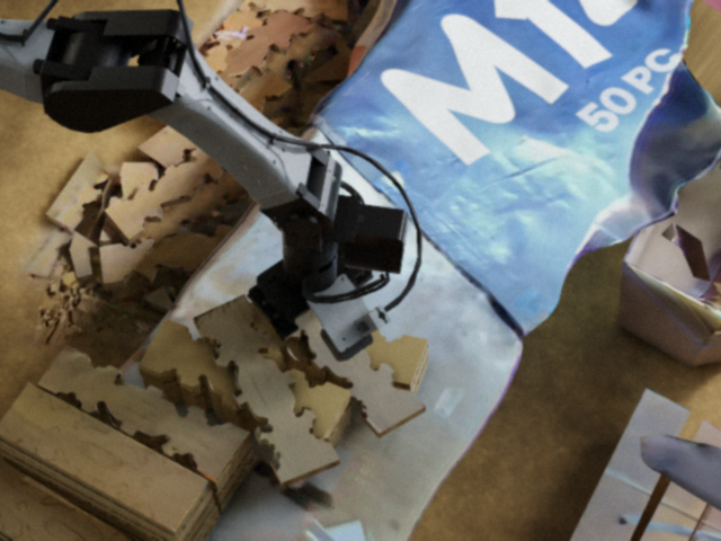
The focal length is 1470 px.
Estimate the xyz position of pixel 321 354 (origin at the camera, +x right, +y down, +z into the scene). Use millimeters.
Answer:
(-44, 94, 1643)

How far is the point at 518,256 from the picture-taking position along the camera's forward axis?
1.787 m

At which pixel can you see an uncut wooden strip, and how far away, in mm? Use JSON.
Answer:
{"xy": [125, 478], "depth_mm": 1549}

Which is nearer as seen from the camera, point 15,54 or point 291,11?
point 15,54

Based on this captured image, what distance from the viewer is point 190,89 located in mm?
1297

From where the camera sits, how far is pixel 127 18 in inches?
51.51

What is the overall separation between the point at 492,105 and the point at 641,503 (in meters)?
0.537

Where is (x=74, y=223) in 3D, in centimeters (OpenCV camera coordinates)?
(-39.8, -6.5, 204.3)

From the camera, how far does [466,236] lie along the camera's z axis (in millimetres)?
1804

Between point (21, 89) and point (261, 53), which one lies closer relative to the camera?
point (21, 89)

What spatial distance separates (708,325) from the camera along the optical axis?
1.846 metres

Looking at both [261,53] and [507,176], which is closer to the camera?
[507,176]

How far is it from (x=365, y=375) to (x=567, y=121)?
1.566ft

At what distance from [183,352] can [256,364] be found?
86mm

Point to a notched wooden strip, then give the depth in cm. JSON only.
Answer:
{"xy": [222, 443], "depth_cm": 157.0}

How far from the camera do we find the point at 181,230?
2.027 meters

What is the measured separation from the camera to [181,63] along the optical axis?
129.7 centimetres

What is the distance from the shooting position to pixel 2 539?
159.7 centimetres

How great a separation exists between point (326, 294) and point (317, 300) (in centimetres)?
5.3
